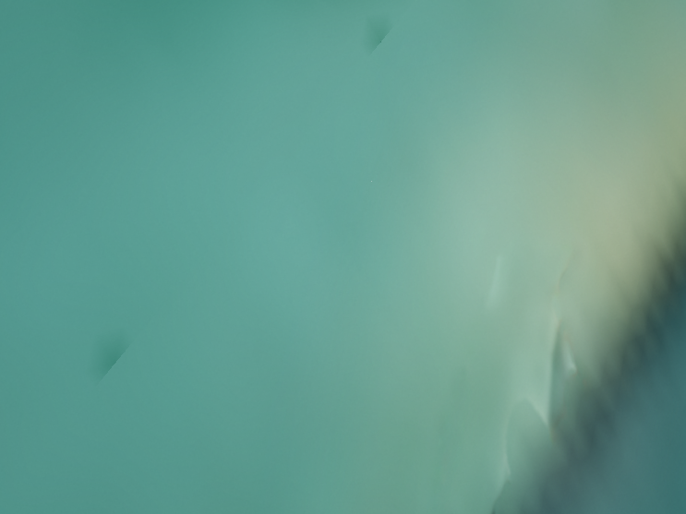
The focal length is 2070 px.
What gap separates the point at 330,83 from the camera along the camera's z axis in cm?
175.9

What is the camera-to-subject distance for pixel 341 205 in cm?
174.9

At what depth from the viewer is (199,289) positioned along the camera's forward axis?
5.284 feet

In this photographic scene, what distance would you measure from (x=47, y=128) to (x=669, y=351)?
2.725 feet

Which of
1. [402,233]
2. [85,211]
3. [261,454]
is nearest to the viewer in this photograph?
[85,211]

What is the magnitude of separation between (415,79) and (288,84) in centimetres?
17.0

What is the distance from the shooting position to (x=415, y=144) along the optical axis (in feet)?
6.019

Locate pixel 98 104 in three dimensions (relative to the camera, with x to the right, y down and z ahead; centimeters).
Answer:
(-18.3, -11.4, 155.4)

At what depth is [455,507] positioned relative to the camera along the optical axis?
181.5 centimetres

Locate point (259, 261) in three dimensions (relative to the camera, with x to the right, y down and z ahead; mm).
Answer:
(-67, 4, 1666)

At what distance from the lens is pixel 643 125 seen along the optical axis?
2122 mm

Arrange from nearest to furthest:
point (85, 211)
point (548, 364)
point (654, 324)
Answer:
point (85, 211) < point (548, 364) < point (654, 324)

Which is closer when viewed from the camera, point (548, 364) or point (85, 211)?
point (85, 211)

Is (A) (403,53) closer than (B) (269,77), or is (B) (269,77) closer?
(B) (269,77)

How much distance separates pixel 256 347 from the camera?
165.0 cm

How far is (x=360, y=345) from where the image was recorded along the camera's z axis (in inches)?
68.73

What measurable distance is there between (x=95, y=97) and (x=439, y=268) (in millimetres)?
414

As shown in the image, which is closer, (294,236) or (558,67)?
(294,236)

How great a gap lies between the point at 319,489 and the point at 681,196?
2.150ft

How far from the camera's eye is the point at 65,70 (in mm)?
1534

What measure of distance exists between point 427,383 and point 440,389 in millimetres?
20

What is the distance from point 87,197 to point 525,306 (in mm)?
542

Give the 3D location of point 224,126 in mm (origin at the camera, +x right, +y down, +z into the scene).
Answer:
(-94, -104, 1654)
